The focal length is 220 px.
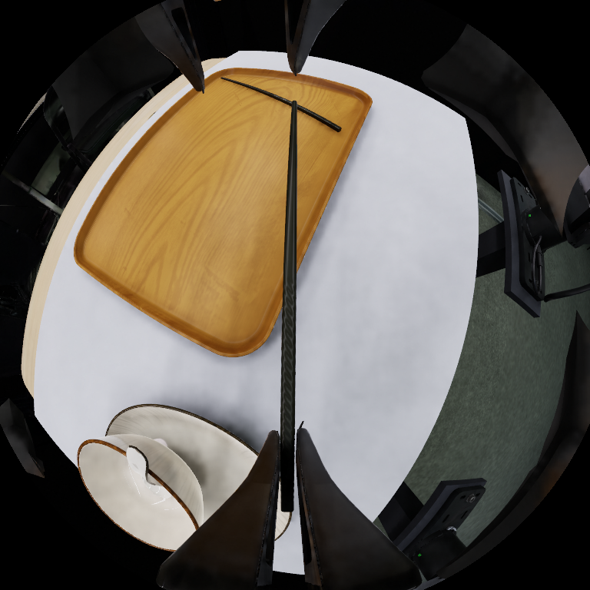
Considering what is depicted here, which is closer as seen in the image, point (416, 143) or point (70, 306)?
point (70, 306)

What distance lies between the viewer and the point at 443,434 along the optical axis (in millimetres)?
727

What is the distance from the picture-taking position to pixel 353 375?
16.8 cm

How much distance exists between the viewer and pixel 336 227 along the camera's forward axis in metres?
0.188

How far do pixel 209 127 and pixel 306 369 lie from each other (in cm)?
28.8

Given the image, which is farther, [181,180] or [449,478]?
[449,478]

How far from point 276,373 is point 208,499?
0.508 ft

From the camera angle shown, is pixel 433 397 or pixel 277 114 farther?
pixel 277 114

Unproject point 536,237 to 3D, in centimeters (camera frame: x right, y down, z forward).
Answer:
(32.8, -7.8, 16.3)

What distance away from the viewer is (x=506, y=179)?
0.206 metres

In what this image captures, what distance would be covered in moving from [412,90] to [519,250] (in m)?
0.334

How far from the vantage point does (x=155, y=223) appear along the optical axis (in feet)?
0.594

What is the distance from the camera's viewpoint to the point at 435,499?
13.8 centimetres

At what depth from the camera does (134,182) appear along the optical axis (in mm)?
189

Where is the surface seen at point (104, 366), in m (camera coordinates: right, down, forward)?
(-0.196, 0.073, 0.161)

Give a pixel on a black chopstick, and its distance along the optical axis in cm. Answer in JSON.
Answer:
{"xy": [291, 290], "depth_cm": 8.6}

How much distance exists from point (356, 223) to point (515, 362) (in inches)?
56.10

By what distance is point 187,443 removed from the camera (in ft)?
0.485
